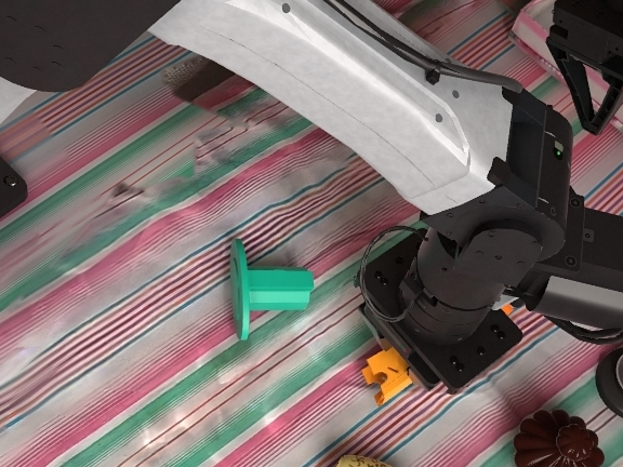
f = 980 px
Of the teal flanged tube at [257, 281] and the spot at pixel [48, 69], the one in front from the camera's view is the spot at pixel [48, 69].
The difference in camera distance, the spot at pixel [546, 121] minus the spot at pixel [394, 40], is 7.2 centimeters.
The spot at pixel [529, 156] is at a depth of 49.4 centimeters.
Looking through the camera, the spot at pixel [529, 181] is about 48.7 centimeters away.
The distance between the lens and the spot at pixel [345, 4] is 42.2 centimeters.
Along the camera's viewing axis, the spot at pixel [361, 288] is 60.6 centimeters out.
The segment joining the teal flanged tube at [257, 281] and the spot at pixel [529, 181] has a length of 29.5 centimeters.
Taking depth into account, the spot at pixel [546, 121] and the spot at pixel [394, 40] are 11.4 centimeters apart.
